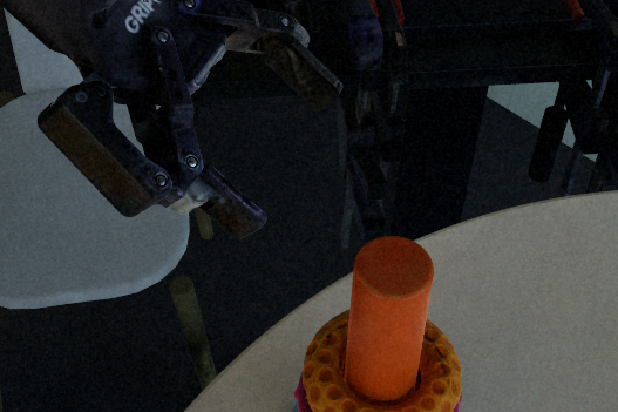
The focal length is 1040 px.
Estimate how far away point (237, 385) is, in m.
0.677
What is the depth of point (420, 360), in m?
0.588
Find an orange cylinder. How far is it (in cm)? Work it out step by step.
Pixel: (392, 360)
Edges: (349, 317), (425, 324)
Apparent size = √((425 - 349)² + (324 - 317)²) = 76 px
Real size ≈ 3.9 cm
Distance = focal length · real size / apparent size = 1040 · 3.9 / 76 = 53.4 cm
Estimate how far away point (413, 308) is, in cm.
50.8
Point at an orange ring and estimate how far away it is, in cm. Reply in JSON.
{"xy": [440, 393], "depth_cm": 56.5}
